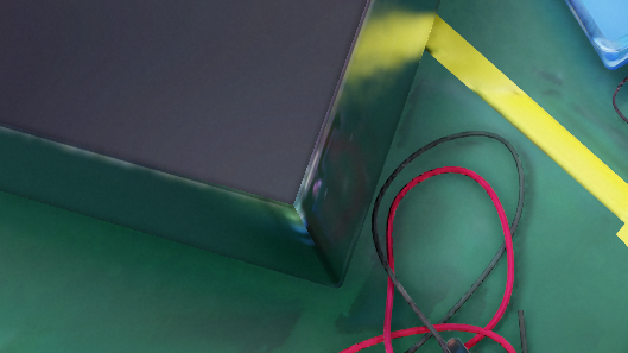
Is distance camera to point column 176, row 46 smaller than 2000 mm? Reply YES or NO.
YES.
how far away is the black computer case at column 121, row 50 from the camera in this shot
997 mm.
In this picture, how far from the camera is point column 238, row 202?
979 mm.
